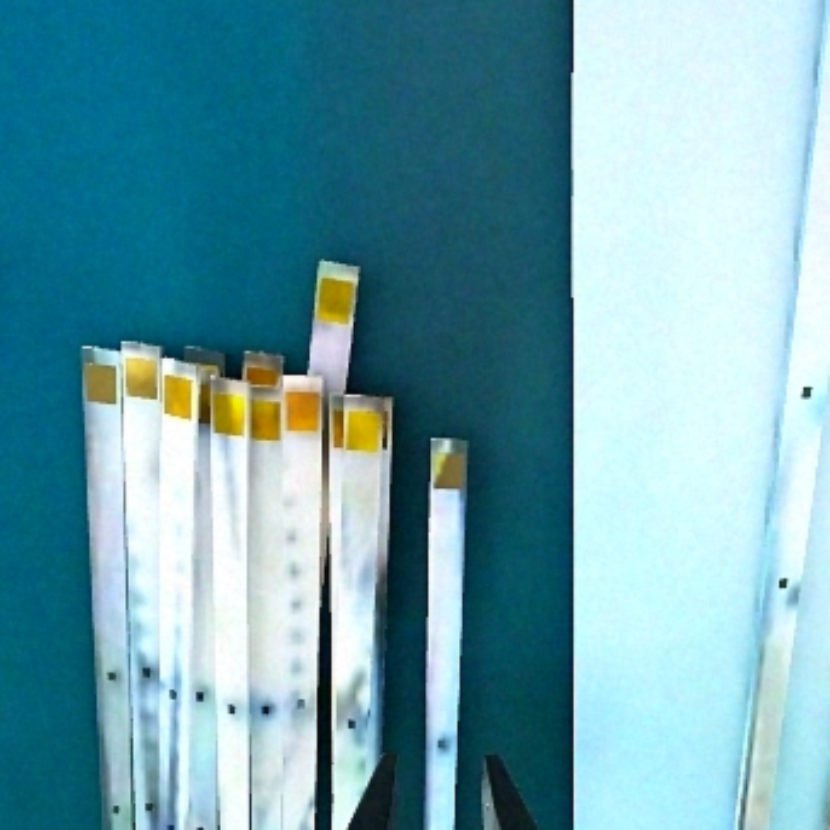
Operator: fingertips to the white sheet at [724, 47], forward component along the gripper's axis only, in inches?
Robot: 1.2 in
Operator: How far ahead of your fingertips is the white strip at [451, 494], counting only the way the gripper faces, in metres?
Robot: 0.033 m
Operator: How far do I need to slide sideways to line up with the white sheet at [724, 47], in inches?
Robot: 2.2 in to the right
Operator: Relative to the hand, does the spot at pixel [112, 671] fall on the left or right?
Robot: left
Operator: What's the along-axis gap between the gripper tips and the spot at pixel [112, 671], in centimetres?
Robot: 3.4 cm
